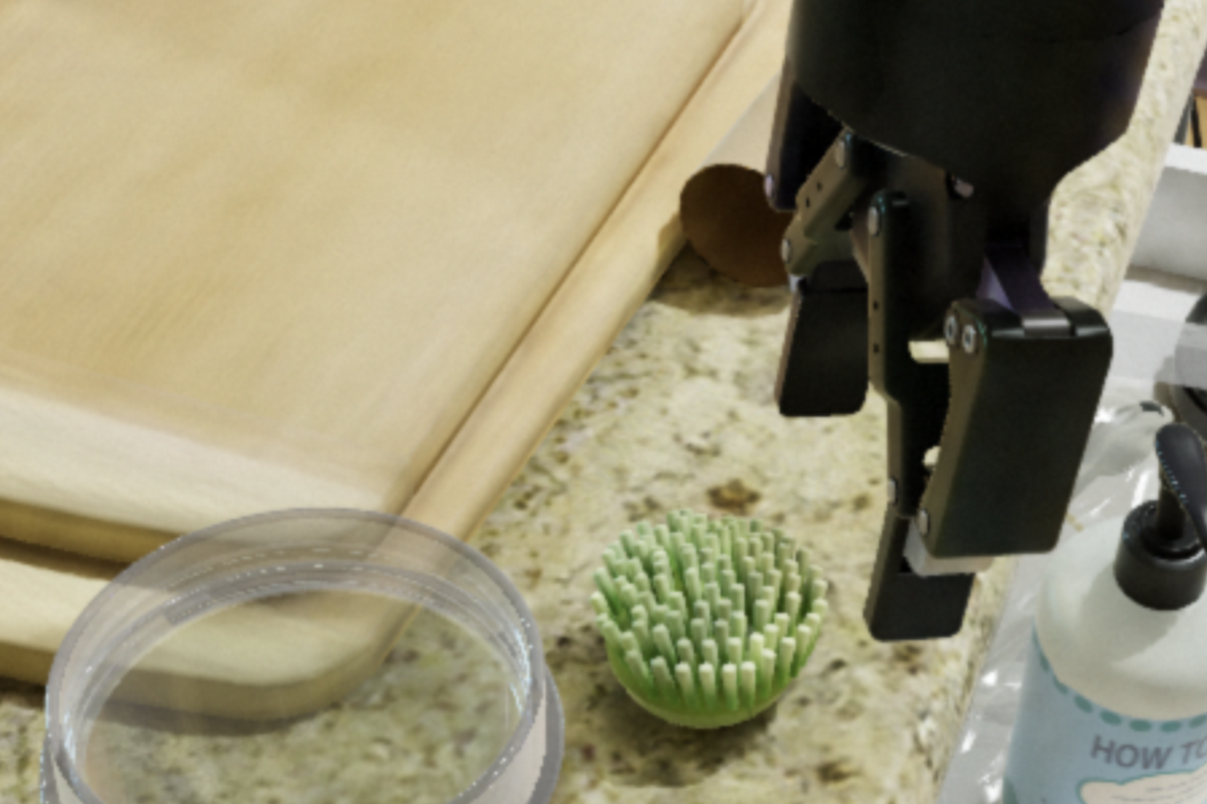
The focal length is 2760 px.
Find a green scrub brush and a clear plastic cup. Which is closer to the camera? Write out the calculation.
Green scrub brush: at (678, 638), depth ≈ 73.8 cm
Clear plastic cup: at (243, 654), depth ≈ 59.9 cm
Comparison: 59.9 < 73.8
Closer: clear plastic cup
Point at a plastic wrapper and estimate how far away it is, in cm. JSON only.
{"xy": [1165, 353], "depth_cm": 104.0}
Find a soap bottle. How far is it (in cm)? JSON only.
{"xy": [1165, 705], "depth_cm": 79.4}
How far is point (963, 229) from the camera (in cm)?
55.3
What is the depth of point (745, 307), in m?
0.90
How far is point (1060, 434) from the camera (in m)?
0.55
